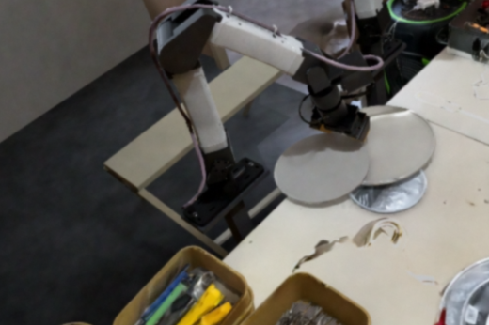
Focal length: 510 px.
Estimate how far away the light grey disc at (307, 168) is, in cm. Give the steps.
True size ~ 21.0 cm
Edge pixels: (274, 168), (368, 168)
Size in pixels = 368 - 274 = 94 px
Depth = focal length * true size / size in pixels = 510 * 21.0 / 94 = 113.9 cm
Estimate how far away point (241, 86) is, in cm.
200.4
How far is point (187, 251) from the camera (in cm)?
88.5
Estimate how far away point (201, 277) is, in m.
0.884
